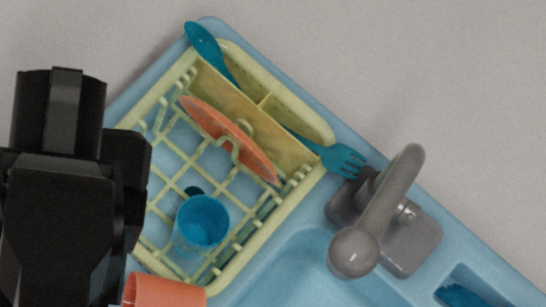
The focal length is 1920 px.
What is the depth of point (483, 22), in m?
1.63
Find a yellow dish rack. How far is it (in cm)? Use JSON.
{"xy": [219, 91], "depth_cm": 147.1}
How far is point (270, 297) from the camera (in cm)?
147.4
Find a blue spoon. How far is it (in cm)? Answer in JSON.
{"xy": [210, 45], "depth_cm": 145.8}
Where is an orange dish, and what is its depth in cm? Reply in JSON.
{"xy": [220, 124], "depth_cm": 144.5}
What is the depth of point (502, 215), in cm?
157.3
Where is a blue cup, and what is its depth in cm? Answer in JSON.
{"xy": [211, 217], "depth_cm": 145.4}
